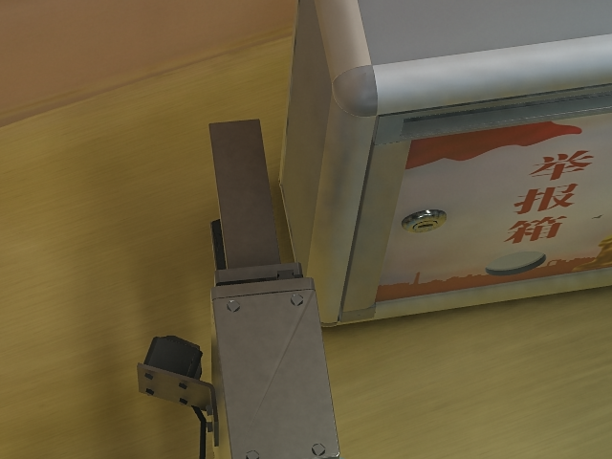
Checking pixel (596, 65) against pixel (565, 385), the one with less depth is pixel (596, 65).
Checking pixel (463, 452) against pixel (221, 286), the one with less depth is pixel (221, 286).
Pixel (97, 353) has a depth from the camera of 1.07 m.
